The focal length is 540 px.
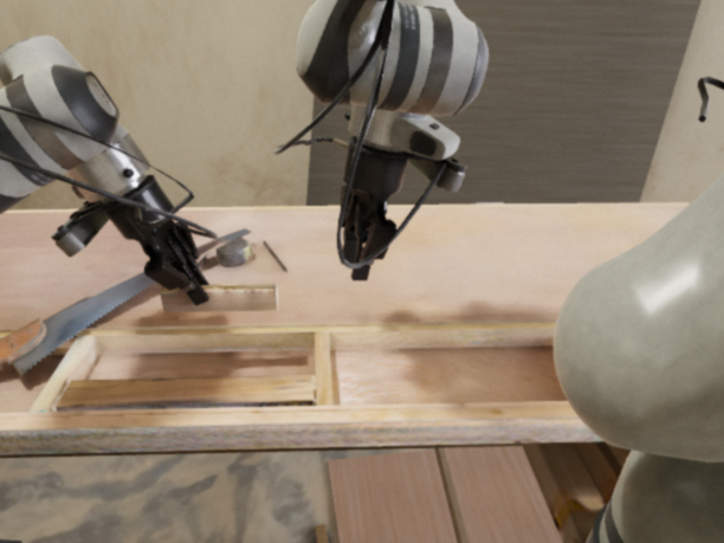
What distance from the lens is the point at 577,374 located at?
27.2cm

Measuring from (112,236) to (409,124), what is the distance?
0.77 metres

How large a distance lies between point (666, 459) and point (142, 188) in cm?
59.2

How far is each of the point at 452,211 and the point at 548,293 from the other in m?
0.37

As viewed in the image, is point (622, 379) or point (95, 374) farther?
point (95, 374)

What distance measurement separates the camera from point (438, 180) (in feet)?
2.16

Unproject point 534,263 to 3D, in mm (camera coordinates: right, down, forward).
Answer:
(328, -16, 1044)

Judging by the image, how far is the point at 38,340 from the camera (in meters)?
0.79

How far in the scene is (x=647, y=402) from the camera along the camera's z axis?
24.4 centimetres

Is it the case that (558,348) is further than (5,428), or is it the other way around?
(5,428)

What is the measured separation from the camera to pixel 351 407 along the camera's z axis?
2.306ft

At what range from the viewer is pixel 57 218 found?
3.888 ft

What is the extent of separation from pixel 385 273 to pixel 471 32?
545 millimetres

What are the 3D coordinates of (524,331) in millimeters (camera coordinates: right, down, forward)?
(259, 97, 870)

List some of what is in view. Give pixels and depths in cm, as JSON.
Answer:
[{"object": "weathered wooden block", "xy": [249, 298], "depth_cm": 75.5}, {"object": "hand saw", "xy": [68, 321], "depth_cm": 82.9}, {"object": "tape measure", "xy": [232, 253], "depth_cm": 99.0}]

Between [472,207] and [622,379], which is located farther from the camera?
[472,207]

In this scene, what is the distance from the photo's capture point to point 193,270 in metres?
0.75

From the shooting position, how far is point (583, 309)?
0.27 metres
